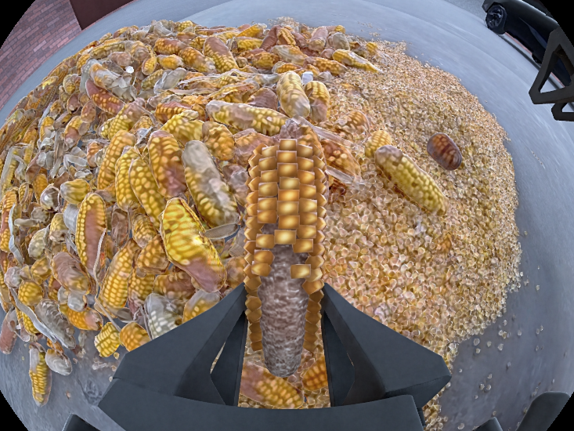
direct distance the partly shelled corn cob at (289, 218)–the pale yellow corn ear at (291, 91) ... 20 centimeters
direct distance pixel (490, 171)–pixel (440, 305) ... 21 centimeters
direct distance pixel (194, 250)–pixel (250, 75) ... 30 centimeters
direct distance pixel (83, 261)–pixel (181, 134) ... 17 centimeters
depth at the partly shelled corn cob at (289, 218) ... 9 centimeters
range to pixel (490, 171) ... 23 centimeters
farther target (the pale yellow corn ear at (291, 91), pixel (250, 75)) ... Pixel (250, 75)
